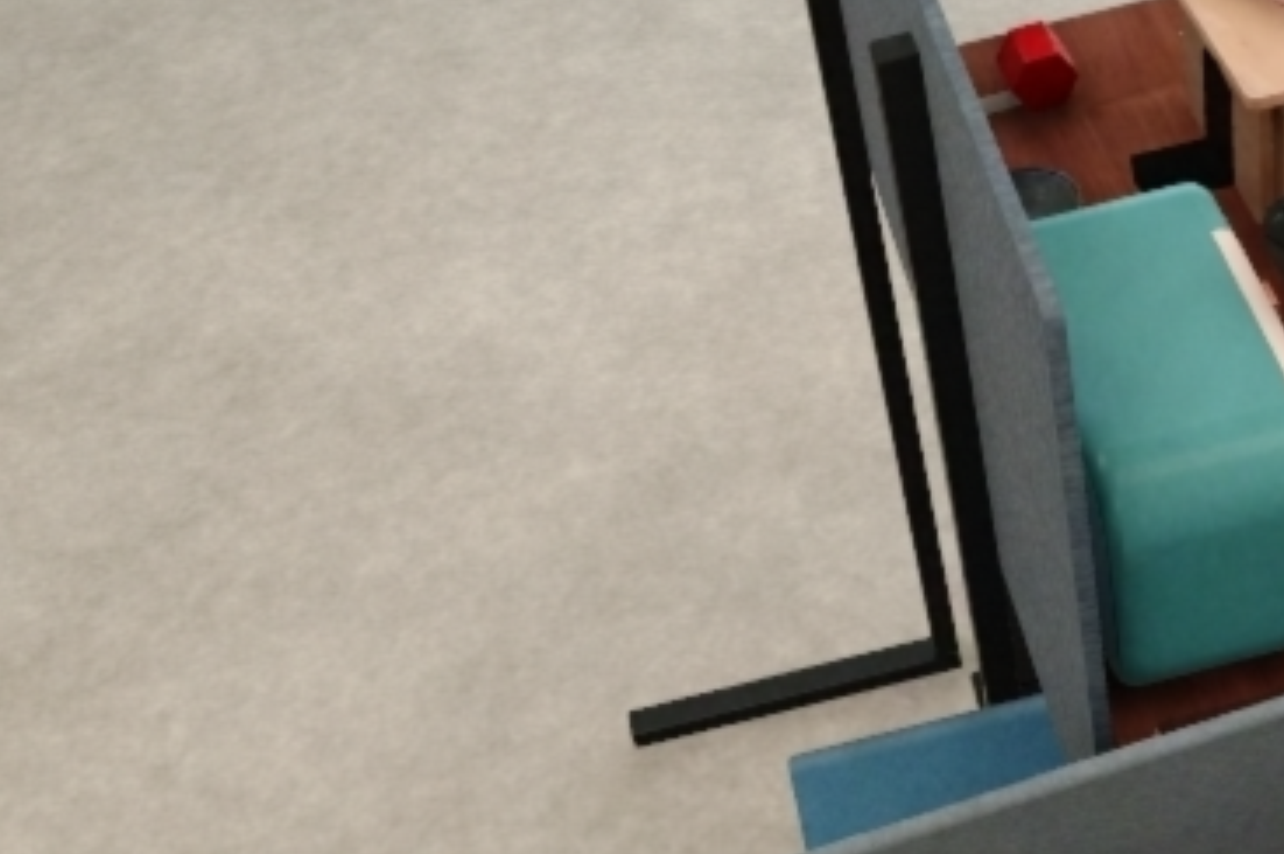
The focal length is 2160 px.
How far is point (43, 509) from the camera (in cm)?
228.7
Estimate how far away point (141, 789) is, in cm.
199.4
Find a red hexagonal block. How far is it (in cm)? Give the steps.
Pixel: (1023, 64)
Edge pixels: (1018, 28), (1056, 104)
Span in pixels = √((1056 - 1018)² + (104 - 28)²) = 85 px
Physical span ≈ 5.4 cm
Depth = focal length × physical span / span in pixels = 2160 × 5.4 / 85 = 137.2 cm
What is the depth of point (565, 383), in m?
2.297
